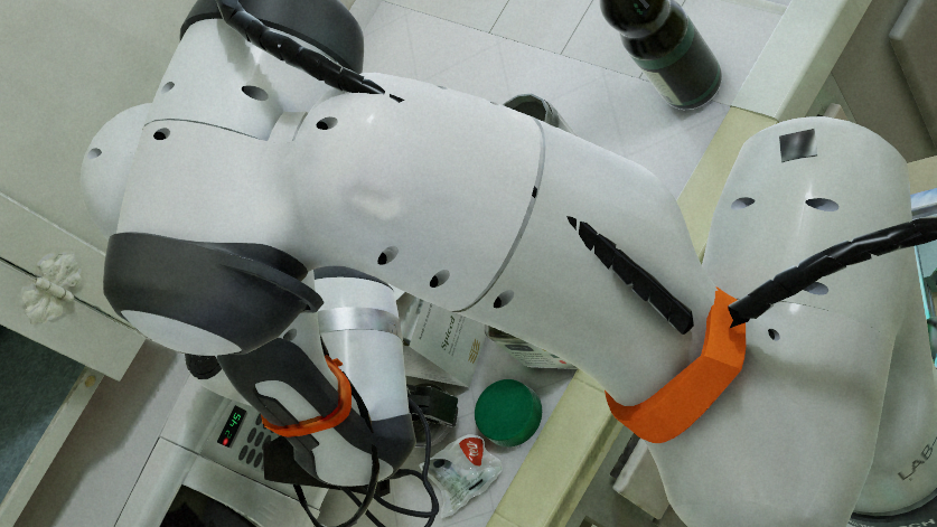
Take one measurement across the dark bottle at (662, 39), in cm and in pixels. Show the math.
Real span ≈ 6.6 cm
Endpoints: (633, 60), (691, 20)
Apparent span = √((691 - 633)² + (60 - 20)²) = 70 px
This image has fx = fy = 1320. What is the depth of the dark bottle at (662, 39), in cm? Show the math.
Depth = focal length × real span / apparent span = 1320 × 6.6 / 70 = 124.5 cm
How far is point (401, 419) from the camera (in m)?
1.059
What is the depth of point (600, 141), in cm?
140.6
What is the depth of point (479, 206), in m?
0.635
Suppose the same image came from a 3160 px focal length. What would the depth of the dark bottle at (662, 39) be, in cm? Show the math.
Depth = focal length × real span / apparent span = 3160 × 6.6 / 70 = 297.9 cm
